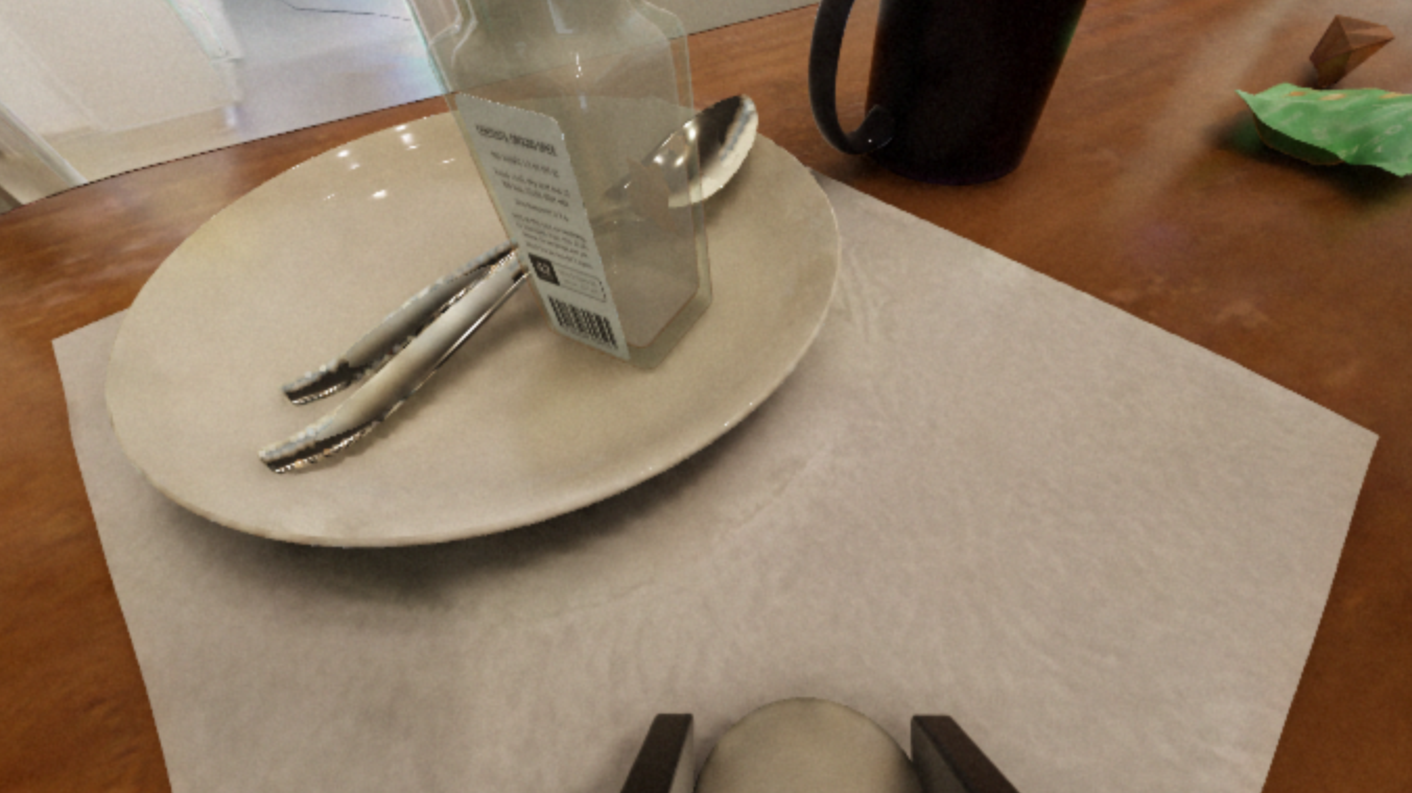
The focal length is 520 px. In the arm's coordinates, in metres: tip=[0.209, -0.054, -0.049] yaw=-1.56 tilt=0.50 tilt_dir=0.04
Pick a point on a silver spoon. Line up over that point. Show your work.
Silver spoon: pixel (326, 428)
Where the gripper would land: (800, 774)
Error right in the picture ≈ -0.128 m
Error up in the picture ≈ 0.079 m
Picture right, in the arm's axes = (cos(yaw), sin(yaw)) = (cos(-1.56), sin(-1.56)) = (0.011, -1.000)
Picture up, in the arm's axes = (-sin(yaw), cos(yaw)) = (1.000, 0.011)
Move = error right × picture right + error up × picture up = -0.128 × (0.011, -1.000) + 0.079 × (1.000, 0.011) = (0.078, 0.129) m
New position = tip + move = (0.209, -0.054) + (0.078, 0.129) = (0.287, 0.075) m
Length of the move = √(0.078² + 0.129²) = 0.151 m
Lined up to begin with (within 0.02 m)? 0.151 ≥ 0.02, so no
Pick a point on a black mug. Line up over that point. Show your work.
Black mug: pixel (940, 86)
Where the gripper would land: (800, 774)
Error right in the picture ≈ 0.067 m
Error up in the picture ≈ 0.231 m
Picture right, in the arm's axes = (cos(yaw), sin(yaw)) = (cos(-1.56), sin(-1.56)) = (0.011, -1.000)
Picture up, in the arm's axes = (-sin(yaw), cos(yaw)) = (1.000, 0.011)
Move = error right × picture right + error up × picture up = 0.067 × (0.011, -1.000) + 0.231 × (1.000, 0.011) = (0.232, -0.064) m
New position = tip + move = (0.209, -0.054) + (0.232, -0.064) = (0.441, -0.118) m
Length of the move = √(0.232² + (-0.064)²) = 0.241 m
Lined up to begin with (within 0.02 m)? 0.241 ≥ 0.02, so no
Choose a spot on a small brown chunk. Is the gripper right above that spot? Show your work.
Small brown chunk: pixel (1350, 46)
Where the gripper would land: (800, 774)
Error right in the picture ≈ 0.304 m
Error up in the picture ≈ 0.319 m
Picture right, in the arm's axes = (cos(yaw), sin(yaw)) = (cos(-1.56), sin(-1.56)) = (0.011, -1.000)
Picture up, in the arm's axes = (-sin(yaw), cos(yaw)) = (1.000, 0.011)
Move = error right × picture right + error up × picture up = 0.304 × (0.011, -1.000) + 0.319 × (1.000, 0.011) = (0.322, -0.300) m
New position = tip + move = (0.209, -0.054) + (0.322, -0.300) = (0.531, -0.354) m
Length of the move = √(0.322² + (-0.300)²) = 0.440 m
Lined up (within 0.02 m)? 0.440 ≥ 0.02, so no
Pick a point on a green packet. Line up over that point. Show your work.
Green packet: pixel (1331, 124)
Where the gripper would land: (800, 774)
Error right in the picture ≈ 0.263 m
Error up in the picture ≈ 0.255 m
Picture right, in the arm's axes = (cos(yaw), sin(yaw)) = (cos(-1.56), sin(-1.56)) = (0.011, -1.000)
Picture up, in the arm's axes = (-sin(yaw), cos(yaw)) = (1.000, 0.011)
Move = error right × picture right + error up × picture up = 0.263 × (0.011, -1.000) + 0.255 × (1.000, 0.011) = (0.258, -0.260) m
New position = tip + move = (0.209, -0.054) + (0.258, -0.260) = (0.467, -0.314) m
Length of the move = √(0.258² + (-0.260)²) = 0.366 m
Lined up to begin with (within 0.02 m)? 0.366 ≥ 0.02, so no
